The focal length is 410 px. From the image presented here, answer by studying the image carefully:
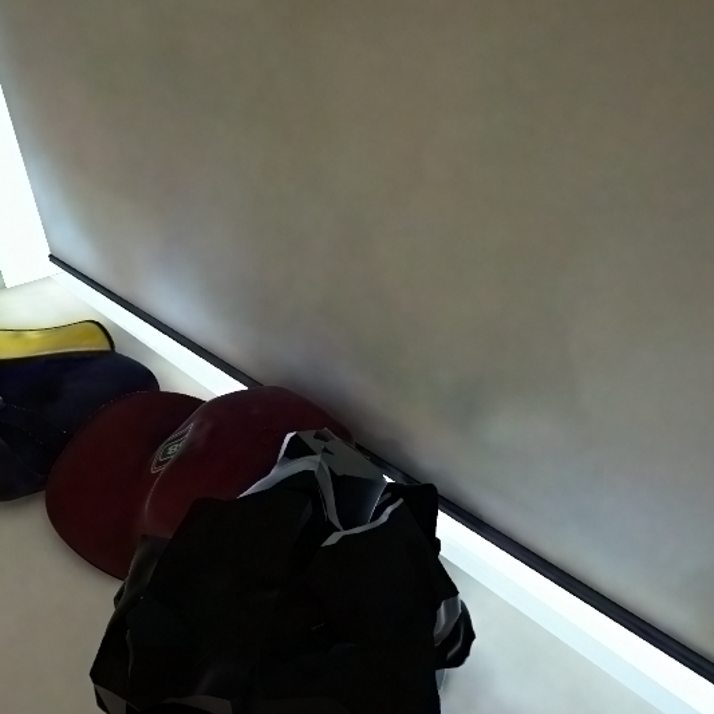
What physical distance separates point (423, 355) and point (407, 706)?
20.9cm

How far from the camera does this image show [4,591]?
0.334 meters

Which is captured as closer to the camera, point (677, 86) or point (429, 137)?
point (677, 86)

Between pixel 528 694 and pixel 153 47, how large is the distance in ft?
1.893

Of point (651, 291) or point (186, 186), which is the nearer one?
point (651, 291)

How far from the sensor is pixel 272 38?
25.3cm

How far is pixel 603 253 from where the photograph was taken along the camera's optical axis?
0.216 metres

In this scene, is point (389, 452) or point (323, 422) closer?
point (323, 422)

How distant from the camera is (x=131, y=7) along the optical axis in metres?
0.302

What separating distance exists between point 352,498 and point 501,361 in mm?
134

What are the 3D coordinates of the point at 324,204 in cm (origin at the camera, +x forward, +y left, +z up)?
(29.8, 2.4, 11.8)

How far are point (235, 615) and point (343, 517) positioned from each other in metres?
0.094

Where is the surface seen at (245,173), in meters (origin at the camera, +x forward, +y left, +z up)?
(0.325, 0.091, 0.154)

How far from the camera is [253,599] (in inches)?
6.74

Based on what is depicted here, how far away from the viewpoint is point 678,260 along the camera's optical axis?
0.655 ft

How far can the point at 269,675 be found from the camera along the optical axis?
147 mm

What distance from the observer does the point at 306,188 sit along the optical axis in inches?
11.81
